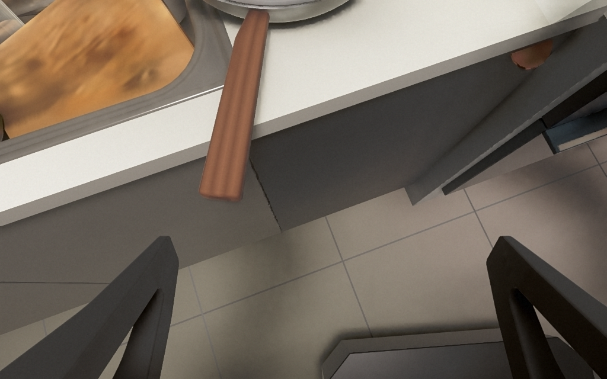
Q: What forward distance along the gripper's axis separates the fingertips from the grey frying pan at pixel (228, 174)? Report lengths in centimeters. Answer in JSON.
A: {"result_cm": 12.2}
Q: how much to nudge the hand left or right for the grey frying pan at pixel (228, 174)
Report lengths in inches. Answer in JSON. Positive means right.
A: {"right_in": -2.4}
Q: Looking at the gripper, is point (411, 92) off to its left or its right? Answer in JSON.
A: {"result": "right"}
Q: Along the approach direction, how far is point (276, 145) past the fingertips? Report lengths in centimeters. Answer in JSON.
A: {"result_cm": 28.9}
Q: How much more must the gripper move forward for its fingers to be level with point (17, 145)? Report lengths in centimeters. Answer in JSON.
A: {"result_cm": 21.0}
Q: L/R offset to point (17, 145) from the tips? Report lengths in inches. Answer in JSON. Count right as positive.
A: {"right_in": -10.8}
